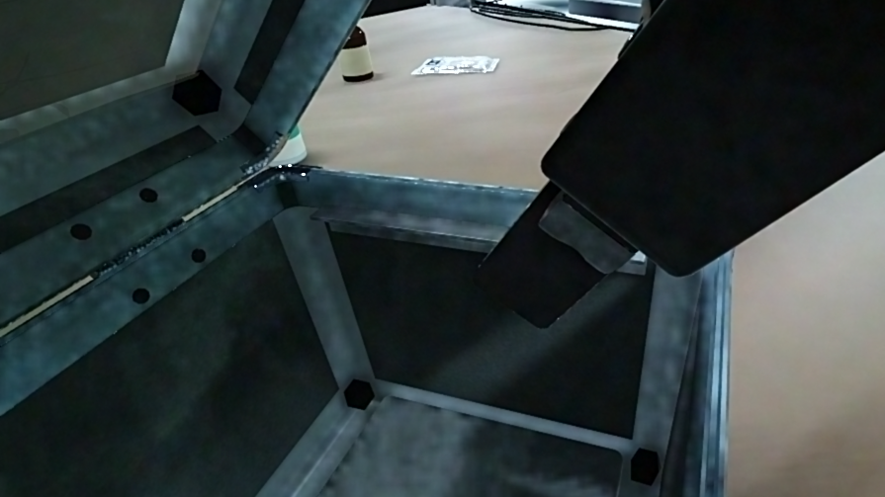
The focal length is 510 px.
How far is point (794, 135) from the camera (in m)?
0.054
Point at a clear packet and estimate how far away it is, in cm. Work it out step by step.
Pixel: (440, 66)
Opposite edges: (422, 65), (496, 63)
Size in pixels = sqrt((496 - 422)^2 + (65 - 63)^2) = 74 px
True size ≈ 11.4 cm
Depth = focal length * true size / size in pixels = 510 * 11.4 / 74 = 78.6 cm
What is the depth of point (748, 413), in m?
0.238
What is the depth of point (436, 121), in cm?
58.2
